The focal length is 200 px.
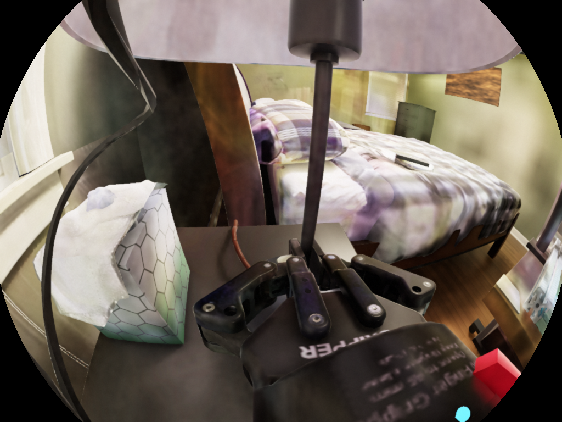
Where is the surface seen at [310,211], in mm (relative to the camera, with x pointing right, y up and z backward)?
(19, 0, -129)

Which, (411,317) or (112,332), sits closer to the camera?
(411,317)

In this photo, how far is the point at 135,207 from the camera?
0.14 meters

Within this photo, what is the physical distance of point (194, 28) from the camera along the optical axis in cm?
11.7

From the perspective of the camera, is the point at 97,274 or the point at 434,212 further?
the point at 434,212

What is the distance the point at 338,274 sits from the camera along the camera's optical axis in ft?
0.32

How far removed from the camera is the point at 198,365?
0.476ft

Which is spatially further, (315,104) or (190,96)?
(190,96)

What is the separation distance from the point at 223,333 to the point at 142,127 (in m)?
0.60

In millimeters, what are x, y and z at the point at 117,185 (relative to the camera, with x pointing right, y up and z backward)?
(-170, 26, -158)

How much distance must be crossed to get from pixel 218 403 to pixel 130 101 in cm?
61.0

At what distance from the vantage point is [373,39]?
120 millimetres

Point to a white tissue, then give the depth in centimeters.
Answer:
(94,275), 8.0 centimeters

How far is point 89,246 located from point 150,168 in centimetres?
53.6

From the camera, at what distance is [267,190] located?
1091mm

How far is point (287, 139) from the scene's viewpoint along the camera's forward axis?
0.63 m

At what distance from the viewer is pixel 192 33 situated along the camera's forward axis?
120mm

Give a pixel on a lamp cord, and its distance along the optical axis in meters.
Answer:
(234, 238), 0.267 meters

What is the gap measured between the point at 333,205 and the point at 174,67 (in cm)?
80.1
